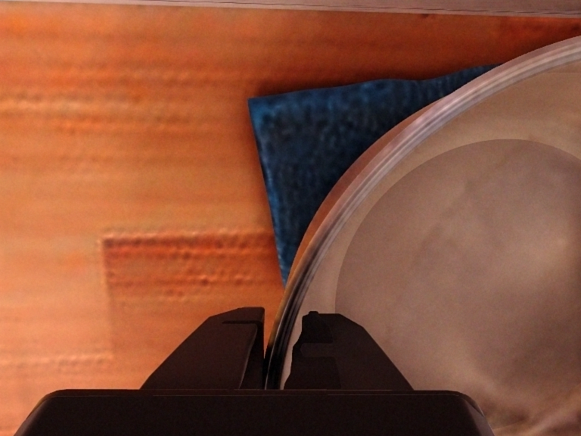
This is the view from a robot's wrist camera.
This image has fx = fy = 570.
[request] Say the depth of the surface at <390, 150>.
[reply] 7.8 centimetres
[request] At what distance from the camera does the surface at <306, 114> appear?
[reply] 12.1 centimetres
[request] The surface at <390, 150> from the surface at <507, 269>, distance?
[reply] 7.3 centimetres
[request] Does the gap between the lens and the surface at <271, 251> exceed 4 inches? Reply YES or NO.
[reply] YES
